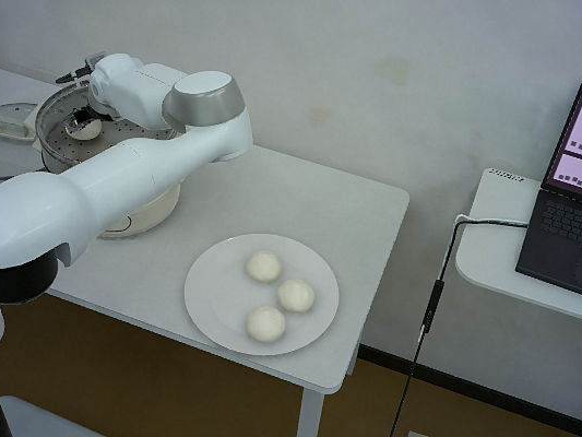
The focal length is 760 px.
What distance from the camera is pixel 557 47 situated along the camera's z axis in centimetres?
147.8

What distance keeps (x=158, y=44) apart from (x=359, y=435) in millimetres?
1218

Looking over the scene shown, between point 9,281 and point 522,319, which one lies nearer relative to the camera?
point 9,281

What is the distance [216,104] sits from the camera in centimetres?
103.6

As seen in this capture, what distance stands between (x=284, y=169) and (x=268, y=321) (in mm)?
505

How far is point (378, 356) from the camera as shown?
232.3 centimetres

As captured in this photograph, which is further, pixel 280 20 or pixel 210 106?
pixel 280 20

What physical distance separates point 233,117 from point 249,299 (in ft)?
1.927

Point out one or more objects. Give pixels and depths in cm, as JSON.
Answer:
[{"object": "white steamed baozi", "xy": [269, 320], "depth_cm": 145.9}]

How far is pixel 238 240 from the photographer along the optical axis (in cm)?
164.8

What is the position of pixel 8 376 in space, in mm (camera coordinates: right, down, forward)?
(-837, 467, 2236)

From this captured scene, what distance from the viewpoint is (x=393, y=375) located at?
2.331 m

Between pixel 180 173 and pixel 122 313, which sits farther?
pixel 122 313

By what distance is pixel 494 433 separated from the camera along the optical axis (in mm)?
2215

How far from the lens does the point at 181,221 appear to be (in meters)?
1.705

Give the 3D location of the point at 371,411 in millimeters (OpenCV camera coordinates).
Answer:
(239, 570, 2238)

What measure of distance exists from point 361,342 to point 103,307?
101.8 centimetres

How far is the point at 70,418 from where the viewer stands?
84.79 inches
